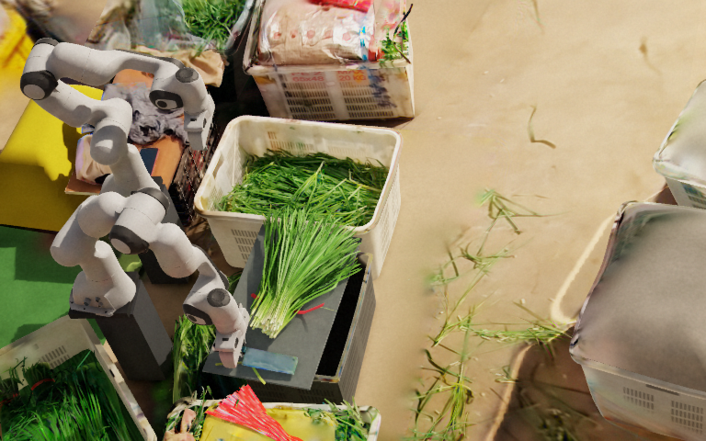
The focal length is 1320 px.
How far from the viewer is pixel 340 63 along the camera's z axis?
16.360ft

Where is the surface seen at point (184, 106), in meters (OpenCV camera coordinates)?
(-0.533, -0.362, 4.176)

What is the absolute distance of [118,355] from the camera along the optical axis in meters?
4.531

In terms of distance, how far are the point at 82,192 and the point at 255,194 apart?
25.58 inches

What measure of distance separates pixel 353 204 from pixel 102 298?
3.252ft

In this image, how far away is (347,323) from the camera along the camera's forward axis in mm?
4634

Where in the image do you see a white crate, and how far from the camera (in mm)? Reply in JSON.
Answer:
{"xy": [355, 90], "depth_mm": 5115}

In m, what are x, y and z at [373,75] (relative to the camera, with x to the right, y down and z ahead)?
(0.079, -0.551, 5.032)

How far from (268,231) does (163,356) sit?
0.584 meters

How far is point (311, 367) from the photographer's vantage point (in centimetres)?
419.0

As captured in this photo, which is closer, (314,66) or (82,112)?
(82,112)

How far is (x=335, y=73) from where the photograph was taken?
504.9 cm

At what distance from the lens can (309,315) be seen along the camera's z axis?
4321 mm

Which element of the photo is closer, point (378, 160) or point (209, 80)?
point (378, 160)

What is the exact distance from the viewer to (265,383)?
164.48 inches

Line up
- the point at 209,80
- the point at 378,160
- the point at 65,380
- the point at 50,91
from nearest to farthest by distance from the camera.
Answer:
the point at 50,91, the point at 65,380, the point at 378,160, the point at 209,80

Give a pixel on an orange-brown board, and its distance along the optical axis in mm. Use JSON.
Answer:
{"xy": [164, 163], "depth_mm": 4930}

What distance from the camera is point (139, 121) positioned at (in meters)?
5.036

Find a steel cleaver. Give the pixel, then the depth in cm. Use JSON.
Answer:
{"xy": [254, 358], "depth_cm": 421.9}

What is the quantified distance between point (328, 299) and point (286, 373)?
303mm
